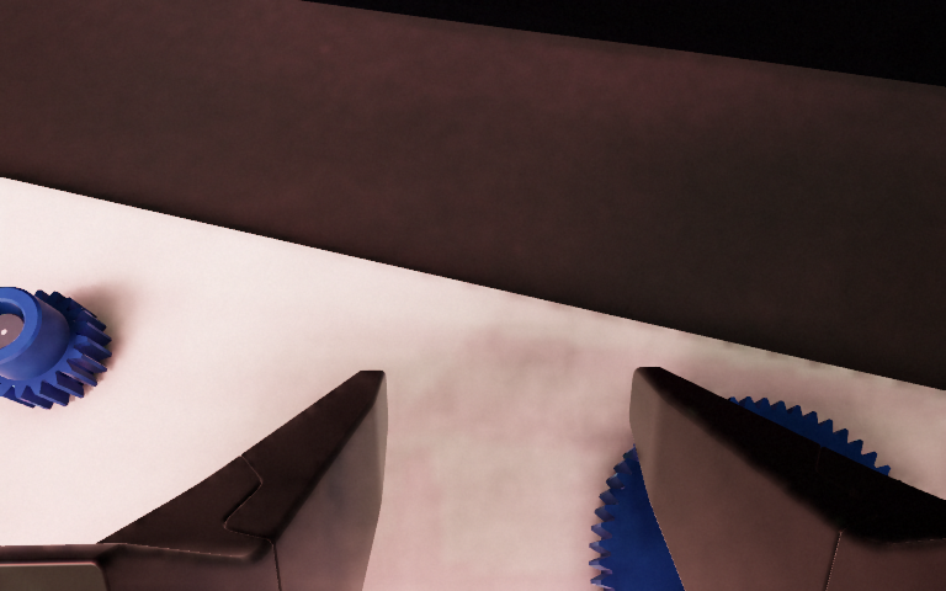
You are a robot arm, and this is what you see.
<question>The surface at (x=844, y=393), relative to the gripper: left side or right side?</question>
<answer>Right</answer>
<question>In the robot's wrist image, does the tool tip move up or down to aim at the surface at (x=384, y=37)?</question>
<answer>Up</answer>
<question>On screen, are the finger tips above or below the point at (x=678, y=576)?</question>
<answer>Above</answer>
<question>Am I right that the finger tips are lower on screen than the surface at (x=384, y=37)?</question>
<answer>Yes</answer>
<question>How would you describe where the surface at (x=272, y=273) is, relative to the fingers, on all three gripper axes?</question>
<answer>49 millimetres to the left, 6 millimetres up and 47 millimetres forward</answer>
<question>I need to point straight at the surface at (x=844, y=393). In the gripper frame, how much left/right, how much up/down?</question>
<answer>74 millimetres to the right and 15 millimetres down</answer>
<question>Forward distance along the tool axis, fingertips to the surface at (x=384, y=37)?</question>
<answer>103 millimetres</answer>
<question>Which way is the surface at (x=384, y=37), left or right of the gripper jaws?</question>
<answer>Left</answer>
